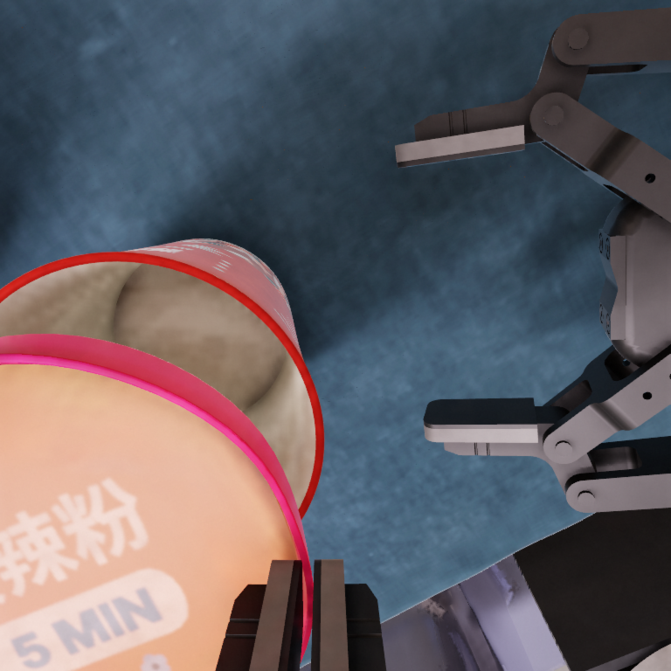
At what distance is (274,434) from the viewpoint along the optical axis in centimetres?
22.9

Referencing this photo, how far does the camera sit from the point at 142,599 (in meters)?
0.13

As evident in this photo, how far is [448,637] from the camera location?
0.47 meters

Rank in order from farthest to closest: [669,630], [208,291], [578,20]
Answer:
[669,630], [208,291], [578,20]

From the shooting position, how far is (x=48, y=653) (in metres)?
0.14

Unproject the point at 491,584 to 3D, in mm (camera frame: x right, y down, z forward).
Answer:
(196, 314, 698)

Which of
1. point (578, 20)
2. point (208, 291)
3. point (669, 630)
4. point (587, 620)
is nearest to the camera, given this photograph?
point (578, 20)

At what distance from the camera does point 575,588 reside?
40.4 cm

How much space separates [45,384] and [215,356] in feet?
0.47

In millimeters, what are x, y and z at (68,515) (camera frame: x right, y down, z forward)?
(-61, 41, 127)

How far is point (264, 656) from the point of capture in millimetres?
99

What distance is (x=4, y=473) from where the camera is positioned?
12.4 centimetres

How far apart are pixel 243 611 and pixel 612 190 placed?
0.16 metres

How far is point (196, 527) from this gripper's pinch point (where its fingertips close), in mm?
32

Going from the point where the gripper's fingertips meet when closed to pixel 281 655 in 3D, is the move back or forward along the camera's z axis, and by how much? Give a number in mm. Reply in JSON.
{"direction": "back", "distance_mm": 24}

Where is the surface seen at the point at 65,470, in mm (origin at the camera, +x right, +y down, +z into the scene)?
(-60, 30, 124)

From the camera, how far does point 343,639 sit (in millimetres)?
103

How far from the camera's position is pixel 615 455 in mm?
194

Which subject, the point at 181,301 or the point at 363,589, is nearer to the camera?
the point at 363,589

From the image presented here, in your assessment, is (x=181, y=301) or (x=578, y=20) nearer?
(x=578, y=20)

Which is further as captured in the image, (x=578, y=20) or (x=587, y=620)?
(x=587, y=620)

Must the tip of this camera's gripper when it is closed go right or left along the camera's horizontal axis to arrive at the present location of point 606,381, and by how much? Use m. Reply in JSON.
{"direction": "right", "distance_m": 0.092}

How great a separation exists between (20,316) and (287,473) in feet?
0.33

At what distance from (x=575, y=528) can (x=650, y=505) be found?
12.15 inches

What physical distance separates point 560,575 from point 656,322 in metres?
0.33

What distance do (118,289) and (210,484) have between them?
0.15 meters

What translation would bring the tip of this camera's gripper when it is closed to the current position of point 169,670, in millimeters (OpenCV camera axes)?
(-35, 21, 15)
